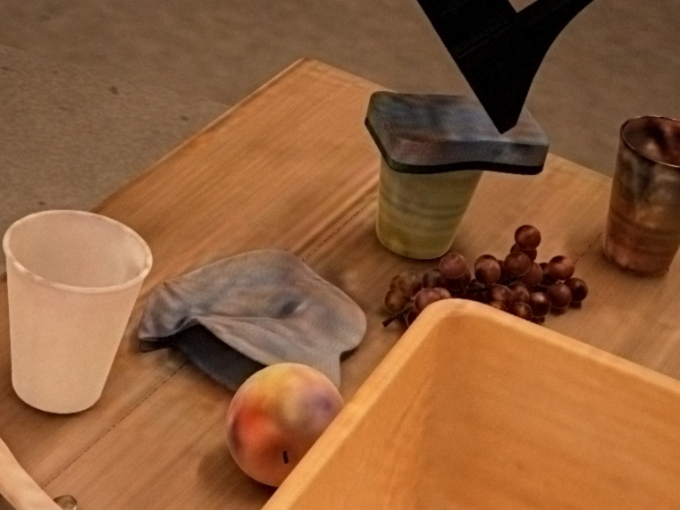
The vector from the spot at pixel (16, 504) to the blue grey cloth seen at (255, 294) has a length of 0.30 m.
The blue grey cloth seen at (255, 294) appears at a camera distance of 1.52 m.
The range from the camera to the dark red grapes seen at (511, 284) is 1.58 m.
The distance separating the white container seen at (56, 314) and the dark red grapes seen at (511, 284) is roughly 0.38 m.
